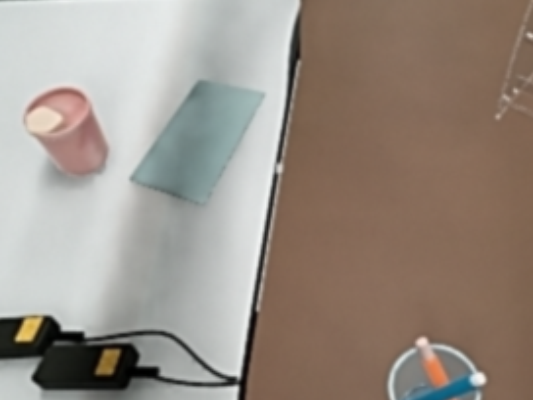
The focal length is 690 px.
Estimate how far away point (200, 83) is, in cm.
111.3
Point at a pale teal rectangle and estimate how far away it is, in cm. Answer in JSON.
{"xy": [206, 130], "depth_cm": 105.6}
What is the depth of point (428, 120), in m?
1.026
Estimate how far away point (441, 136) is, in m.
1.007
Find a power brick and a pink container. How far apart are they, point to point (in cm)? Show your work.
Power brick: pixel (110, 375), depth ≈ 81.7 cm
Pink container: pixel (73, 140), depth ≈ 96.3 cm
Gap in the image plane ≈ 32.0 cm
Depth gap = 96.3 - 81.7 = 14.6 cm
Straight-line distance = sqrt(gap in the image plane^2 + depth gap^2) = sqrt(32.0^2 + 14.6^2) = 35.2 cm
